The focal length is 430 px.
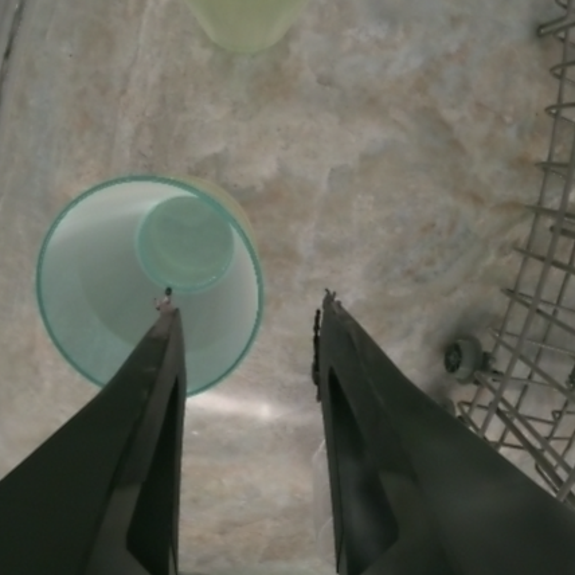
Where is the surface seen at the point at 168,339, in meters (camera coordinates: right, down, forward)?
(-0.022, 0.010, 0.078)

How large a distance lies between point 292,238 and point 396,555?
0.244m

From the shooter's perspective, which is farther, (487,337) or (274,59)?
(487,337)

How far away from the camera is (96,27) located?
0.755 feet

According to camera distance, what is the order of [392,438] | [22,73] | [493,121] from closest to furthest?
[392,438]
[22,73]
[493,121]

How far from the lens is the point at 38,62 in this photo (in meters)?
0.231

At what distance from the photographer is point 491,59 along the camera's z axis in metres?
0.261

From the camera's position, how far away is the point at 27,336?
28.1cm

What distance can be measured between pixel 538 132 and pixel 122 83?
301 mm

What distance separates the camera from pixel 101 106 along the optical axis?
0.246m

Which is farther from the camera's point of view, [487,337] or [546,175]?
[487,337]

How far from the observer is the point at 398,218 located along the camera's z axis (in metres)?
0.285

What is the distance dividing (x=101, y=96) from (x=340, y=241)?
0.187 metres

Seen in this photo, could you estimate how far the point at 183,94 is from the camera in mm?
250

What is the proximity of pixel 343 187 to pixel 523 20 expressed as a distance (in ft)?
0.669

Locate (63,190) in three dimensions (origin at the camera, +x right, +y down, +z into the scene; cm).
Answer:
(-14.9, -6.6, 25.7)

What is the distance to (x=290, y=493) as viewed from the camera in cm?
33.9

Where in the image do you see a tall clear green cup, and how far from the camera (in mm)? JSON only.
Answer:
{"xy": [262, 4], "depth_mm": 147}

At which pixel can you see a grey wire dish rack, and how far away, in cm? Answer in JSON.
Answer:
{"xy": [468, 368], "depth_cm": 28.4}
